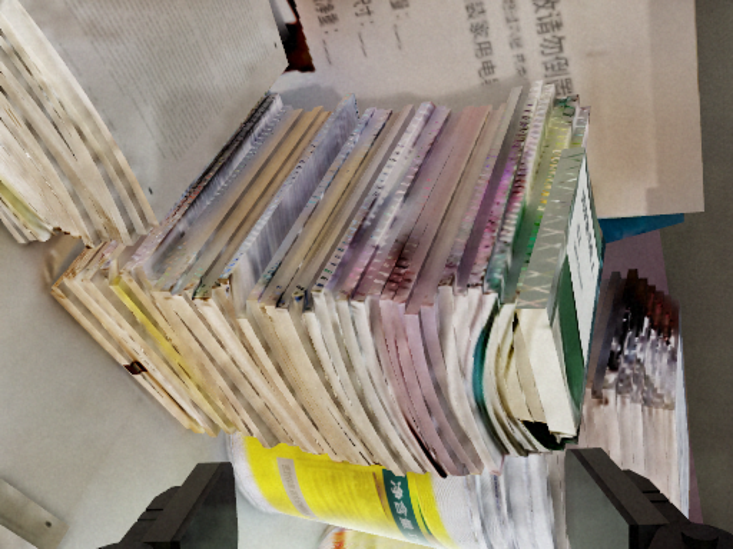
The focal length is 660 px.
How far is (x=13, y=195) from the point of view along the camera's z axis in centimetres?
53.4

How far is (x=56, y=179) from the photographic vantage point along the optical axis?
479 millimetres

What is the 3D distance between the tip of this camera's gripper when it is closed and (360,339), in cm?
32.0

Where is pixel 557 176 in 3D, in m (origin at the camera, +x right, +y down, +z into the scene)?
(0.136, -0.070, 0.472)

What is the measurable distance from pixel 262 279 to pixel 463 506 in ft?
1.104

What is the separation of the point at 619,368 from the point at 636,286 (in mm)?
210

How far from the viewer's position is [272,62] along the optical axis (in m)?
0.654

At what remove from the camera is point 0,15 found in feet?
1.305

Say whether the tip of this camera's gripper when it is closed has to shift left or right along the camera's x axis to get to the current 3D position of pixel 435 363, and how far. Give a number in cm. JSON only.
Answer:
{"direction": "right", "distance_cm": 4.2}

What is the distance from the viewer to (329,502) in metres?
0.757

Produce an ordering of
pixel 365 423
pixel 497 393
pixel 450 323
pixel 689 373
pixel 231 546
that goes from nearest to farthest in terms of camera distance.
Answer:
1. pixel 231 546
2. pixel 450 323
3. pixel 497 393
4. pixel 365 423
5. pixel 689 373

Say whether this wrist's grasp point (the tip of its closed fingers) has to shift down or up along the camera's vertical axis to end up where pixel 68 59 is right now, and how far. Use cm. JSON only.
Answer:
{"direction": "up", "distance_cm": 18.9}

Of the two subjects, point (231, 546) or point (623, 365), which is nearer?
point (231, 546)

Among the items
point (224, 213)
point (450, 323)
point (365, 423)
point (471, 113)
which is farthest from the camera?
point (471, 113)

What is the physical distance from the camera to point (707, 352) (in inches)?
63.65

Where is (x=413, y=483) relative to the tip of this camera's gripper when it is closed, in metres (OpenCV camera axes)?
(0.041, 0.169, 0.542)

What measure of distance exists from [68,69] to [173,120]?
0.104 meters

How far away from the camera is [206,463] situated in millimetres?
141

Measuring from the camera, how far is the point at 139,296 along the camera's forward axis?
55.2 centimetres

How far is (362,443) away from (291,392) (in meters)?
0.082

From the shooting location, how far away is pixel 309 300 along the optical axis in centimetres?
46.8

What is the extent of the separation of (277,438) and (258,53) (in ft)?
1.221

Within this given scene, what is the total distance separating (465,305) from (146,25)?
31.7 centimetres

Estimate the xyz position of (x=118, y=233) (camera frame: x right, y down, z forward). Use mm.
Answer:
(-194, -32, 517)

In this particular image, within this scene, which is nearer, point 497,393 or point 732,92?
point 497,393

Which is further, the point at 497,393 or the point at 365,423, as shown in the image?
the point at 365,423

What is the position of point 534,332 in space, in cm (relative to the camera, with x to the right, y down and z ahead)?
(9.4, 3.3, 37.2)
